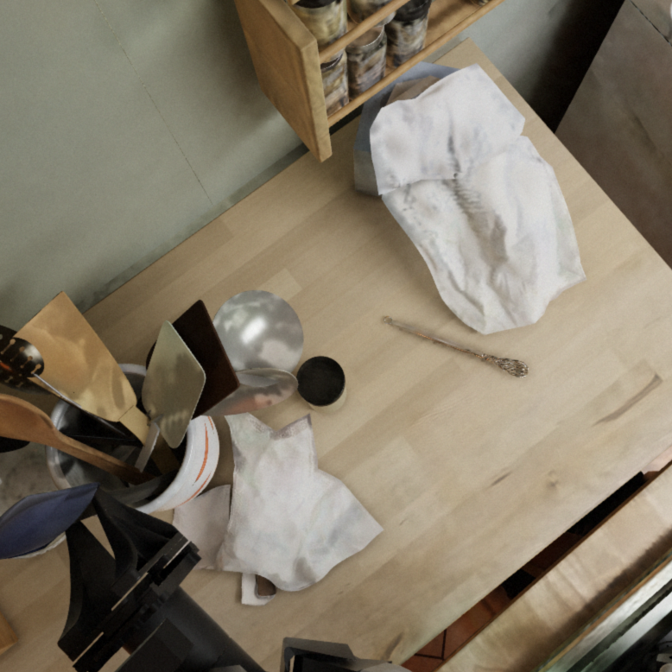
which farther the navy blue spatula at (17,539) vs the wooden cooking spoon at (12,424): The wooden cooking spoon
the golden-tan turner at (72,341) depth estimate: 785 millimetres
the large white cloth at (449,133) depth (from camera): 861 millimetres
